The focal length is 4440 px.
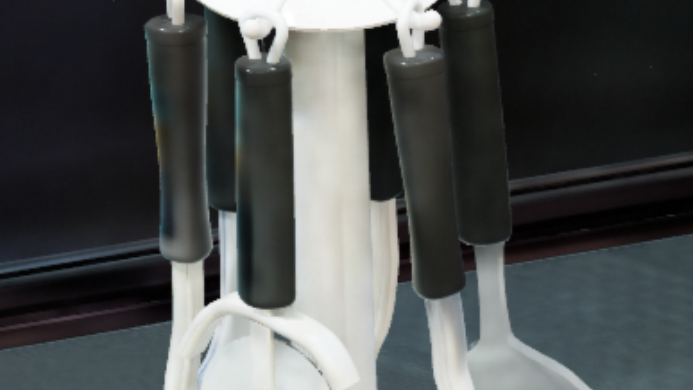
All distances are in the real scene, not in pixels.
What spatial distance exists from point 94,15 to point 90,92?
24 mm

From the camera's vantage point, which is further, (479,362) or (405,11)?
(479,362)

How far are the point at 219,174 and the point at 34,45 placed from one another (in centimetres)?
25.6

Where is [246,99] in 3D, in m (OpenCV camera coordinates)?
(-0.022, -0.021, 0.992)

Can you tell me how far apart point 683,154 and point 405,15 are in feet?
1.341

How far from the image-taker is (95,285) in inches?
51.77

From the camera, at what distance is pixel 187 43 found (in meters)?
1.015

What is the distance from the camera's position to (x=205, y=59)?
1.022 meters

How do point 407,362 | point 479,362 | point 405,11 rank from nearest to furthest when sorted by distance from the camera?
point 405,11 → point 479,362 → point 407,362

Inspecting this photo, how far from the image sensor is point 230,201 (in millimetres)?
1062

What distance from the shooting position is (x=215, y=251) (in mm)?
1326

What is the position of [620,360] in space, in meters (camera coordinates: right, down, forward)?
(0.079, 0.048, 1.290)

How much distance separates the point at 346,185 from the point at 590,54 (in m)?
0.352

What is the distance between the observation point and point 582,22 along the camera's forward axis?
1.367 meters

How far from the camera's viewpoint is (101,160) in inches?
52.24

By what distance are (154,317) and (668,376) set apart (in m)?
0.158

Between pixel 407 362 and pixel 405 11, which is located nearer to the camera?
pixel 405 11

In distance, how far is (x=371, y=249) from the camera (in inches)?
41.14

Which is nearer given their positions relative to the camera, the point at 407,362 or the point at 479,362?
the point at 479,362

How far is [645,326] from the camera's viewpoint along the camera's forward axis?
1312 mm

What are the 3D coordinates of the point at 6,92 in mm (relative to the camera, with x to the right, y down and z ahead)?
(-100, -30, 1308)

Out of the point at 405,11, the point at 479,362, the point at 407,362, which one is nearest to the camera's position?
the point at 405,11

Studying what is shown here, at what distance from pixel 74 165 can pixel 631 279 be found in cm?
17.2
